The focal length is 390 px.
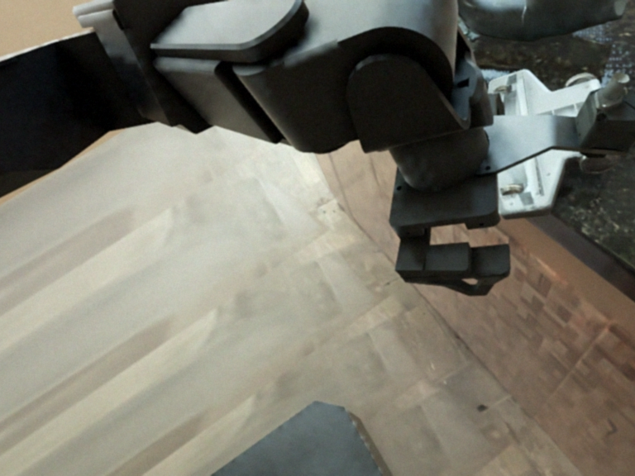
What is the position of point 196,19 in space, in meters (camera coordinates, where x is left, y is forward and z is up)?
(0.077, 0.258, 0.142)

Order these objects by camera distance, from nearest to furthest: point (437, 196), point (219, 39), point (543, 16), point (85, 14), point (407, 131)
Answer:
1. point (407, 131)
2. point (219, 39)
3. point (437, 196)
4. point (85, 14)
5. point (543, 16)

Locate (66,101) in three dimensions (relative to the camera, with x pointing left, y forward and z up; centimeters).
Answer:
(22.2, 36.4, 12.3)

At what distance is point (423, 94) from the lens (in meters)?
0.170

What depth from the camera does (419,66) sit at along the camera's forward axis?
0.535 ft

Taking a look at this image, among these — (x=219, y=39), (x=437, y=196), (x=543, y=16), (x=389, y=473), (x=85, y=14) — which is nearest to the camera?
(x=219, y=39)

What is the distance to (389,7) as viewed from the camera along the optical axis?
165mm

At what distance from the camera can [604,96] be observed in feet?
0.618

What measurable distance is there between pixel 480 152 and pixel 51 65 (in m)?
0.364

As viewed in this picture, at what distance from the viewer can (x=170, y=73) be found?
27.8 cm

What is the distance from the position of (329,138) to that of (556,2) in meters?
0.483

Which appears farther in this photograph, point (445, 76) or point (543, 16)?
point (543, 16)

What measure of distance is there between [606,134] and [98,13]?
350 millimetres

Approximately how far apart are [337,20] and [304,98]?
39 millimetres

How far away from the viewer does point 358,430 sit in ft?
3.495

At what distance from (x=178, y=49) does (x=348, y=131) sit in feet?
0.413

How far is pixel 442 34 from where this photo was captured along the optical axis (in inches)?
6.48

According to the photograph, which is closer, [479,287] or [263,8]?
[263,8]

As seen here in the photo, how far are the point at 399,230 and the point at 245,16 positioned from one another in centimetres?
14.8

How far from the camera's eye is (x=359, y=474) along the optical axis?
98.2 cm

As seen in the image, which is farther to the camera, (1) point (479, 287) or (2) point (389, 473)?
(2) point (389, 473)

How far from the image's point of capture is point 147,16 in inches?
11.15

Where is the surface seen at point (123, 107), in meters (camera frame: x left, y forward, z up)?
(0.185, 0.389, 0.126)
